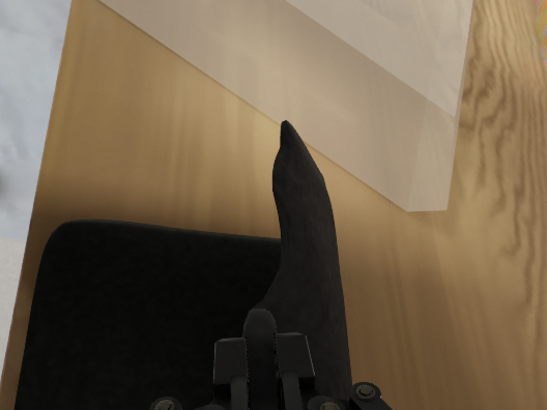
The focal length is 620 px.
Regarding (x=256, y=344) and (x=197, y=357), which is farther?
(x=197, y=357)

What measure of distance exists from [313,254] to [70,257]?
12.2cm

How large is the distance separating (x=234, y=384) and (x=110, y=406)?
12.8 centimetres

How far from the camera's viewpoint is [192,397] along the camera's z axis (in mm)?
273

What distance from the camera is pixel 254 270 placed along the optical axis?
0.31 m

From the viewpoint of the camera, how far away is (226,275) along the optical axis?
1.008 feet

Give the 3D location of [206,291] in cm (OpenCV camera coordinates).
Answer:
(-3.2, 4.2, 29.9)

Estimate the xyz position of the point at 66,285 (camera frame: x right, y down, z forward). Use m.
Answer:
(-0.093, 0.036, 0.276)

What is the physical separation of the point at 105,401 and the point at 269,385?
122mm

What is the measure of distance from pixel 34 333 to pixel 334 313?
128 mm

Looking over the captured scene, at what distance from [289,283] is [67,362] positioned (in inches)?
4.46

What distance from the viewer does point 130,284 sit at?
28.7 centimetres

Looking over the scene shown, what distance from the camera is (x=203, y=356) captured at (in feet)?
0.93

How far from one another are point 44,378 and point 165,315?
59 mm

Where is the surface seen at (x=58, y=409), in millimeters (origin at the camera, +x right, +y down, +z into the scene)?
(-87, 83, 250)

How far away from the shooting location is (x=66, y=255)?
0.28 m

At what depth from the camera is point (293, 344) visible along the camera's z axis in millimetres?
163

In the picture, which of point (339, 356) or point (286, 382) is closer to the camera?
point (286, 382)

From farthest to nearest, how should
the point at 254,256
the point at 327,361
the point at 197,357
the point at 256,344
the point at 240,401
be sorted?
the point at 254,256
the point at 197,357
the point at 327,361
the point at 256,344
the point at 240,401

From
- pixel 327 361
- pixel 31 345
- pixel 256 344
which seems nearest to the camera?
pixel 256 344

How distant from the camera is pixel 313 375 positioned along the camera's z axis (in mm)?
153

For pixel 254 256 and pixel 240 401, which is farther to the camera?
pixel 254 256

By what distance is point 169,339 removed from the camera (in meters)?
0.28
